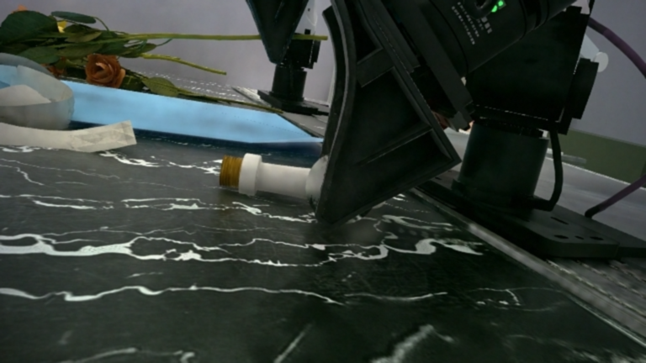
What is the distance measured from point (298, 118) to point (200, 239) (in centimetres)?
60.2

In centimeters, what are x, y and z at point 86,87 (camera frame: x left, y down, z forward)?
(28.6, -11.3, 59.5)

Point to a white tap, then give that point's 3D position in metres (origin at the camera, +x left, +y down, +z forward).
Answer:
(272, 175), at (0.033, -0.004, 0.316)

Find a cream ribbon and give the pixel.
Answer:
(29, 107)

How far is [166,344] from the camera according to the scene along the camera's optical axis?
0.491ft

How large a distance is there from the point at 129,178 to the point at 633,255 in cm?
36.1

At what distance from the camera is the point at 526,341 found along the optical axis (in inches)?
7.79

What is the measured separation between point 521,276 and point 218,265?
0.167 meters

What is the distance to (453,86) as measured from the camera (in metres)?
0.252

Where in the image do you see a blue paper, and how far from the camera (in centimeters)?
(248, 126), 55.1 centimeters

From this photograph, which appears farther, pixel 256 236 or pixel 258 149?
pixel 258 149

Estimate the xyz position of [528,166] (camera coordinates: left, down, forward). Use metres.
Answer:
(-0.161, -0.012, 0.384)

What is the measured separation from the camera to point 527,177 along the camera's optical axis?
1.270ft

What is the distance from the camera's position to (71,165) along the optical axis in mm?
305

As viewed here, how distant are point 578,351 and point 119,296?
0.178m

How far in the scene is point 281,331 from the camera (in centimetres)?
17.0

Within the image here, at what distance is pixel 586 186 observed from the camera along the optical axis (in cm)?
70.0

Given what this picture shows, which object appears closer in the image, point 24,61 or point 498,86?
point 498,86

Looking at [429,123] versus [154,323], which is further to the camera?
[429,123]

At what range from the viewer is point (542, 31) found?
1.168ft
